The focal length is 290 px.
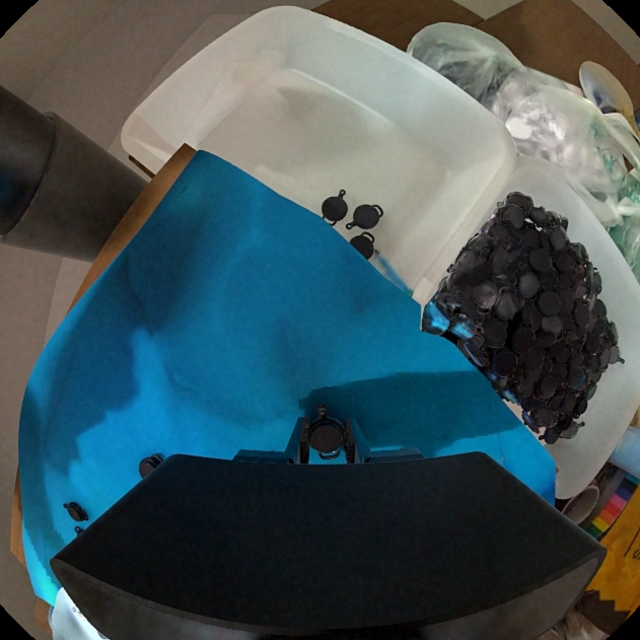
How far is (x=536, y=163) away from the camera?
196mm

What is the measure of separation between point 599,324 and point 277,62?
1.649ft

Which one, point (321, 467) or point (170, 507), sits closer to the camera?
point (170, 507)

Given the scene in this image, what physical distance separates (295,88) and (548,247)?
1.089 feet

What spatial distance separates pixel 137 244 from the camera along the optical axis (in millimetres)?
192

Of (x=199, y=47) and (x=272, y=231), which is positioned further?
(x=199, y=47)

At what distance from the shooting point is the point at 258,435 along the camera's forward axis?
193 millimetres

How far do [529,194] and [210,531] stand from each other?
14.16 inches

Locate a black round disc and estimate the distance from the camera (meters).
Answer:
(322, 440), 0.175 meters

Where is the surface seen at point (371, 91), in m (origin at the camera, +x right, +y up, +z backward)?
(0.057, 0.255, -0.256)

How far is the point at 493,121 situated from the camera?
19.9 centimetres

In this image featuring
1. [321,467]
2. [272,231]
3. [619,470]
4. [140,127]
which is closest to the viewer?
[321,467]

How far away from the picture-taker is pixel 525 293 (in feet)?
0.759

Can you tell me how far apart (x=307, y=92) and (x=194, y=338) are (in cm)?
30.2

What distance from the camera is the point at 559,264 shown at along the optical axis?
223mm

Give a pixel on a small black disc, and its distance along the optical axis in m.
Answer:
(456, 289), 0.219 m

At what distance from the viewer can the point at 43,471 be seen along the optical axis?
0.650 feet

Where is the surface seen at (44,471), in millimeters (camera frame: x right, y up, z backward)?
(-316, -172, -198)

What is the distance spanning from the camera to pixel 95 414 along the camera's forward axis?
19.4cm
